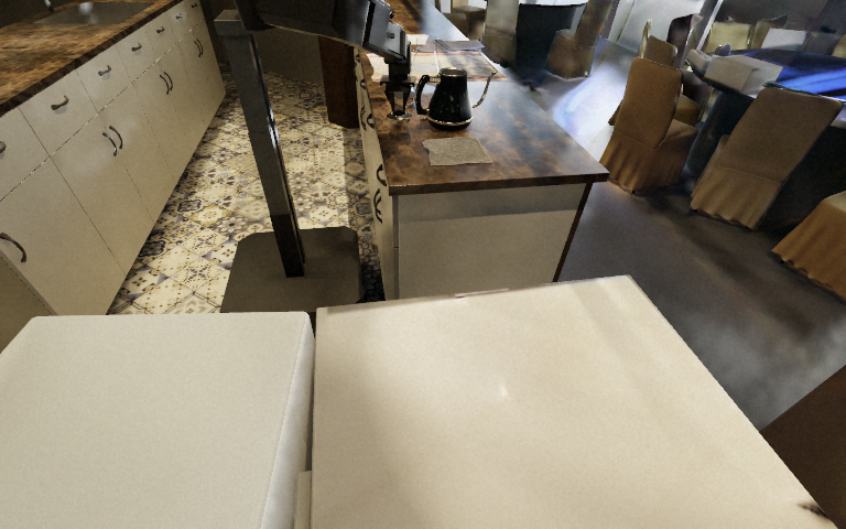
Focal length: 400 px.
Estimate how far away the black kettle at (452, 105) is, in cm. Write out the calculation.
Actual size ≈ 20.5 cm
Opposite edges: (450, 132), (457, 68)
Size in the image = √((457 − 450)² + (132 − 68)²) = 64 px
Depth = focal length × actual size ÷ size in the image = 400 × 20.5 ÷ 64 = 128.1 cm
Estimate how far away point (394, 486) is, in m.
0.641
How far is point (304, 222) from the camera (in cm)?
257.4
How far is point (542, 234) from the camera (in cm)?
129.2
